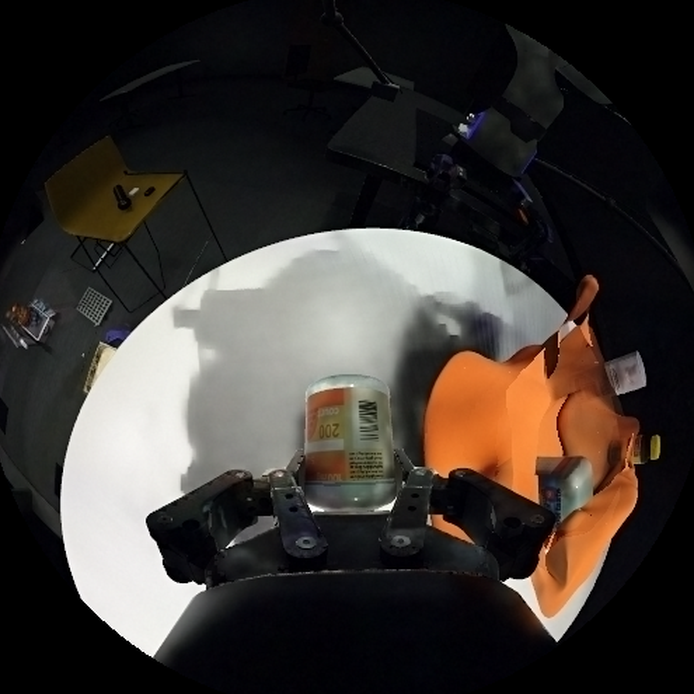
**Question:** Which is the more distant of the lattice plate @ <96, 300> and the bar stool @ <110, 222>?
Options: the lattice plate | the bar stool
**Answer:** the lattice plate

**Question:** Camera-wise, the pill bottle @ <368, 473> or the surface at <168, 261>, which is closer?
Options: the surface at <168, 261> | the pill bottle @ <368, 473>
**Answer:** the pill bottle @ <368, 473>

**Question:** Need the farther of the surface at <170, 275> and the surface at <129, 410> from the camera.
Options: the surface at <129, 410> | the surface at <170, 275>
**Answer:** the surface at <170, 275>

